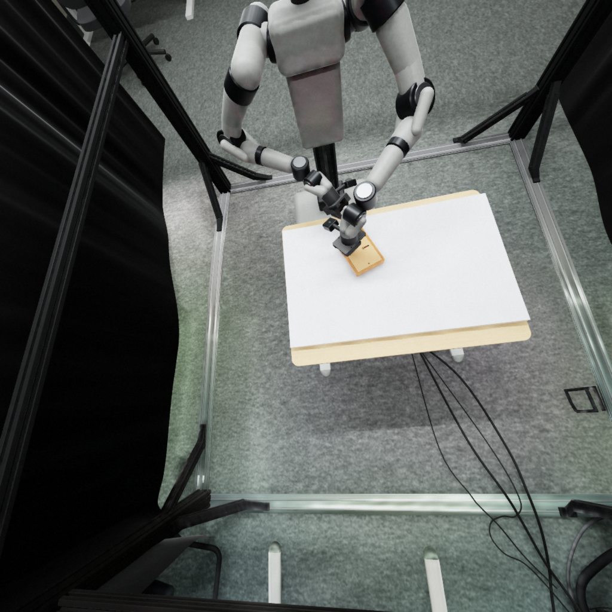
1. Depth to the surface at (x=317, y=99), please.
0.875 m
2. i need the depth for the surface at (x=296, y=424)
1.465 m
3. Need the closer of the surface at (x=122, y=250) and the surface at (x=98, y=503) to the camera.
the surface at (x=98, y=503)
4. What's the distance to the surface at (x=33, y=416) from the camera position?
0.693 m
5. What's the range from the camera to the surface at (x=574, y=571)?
1.104 m
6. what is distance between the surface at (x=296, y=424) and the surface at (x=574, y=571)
1.312 m
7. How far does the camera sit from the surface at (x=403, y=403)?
1.399 m
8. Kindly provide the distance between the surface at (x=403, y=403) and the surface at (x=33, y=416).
1.439 m
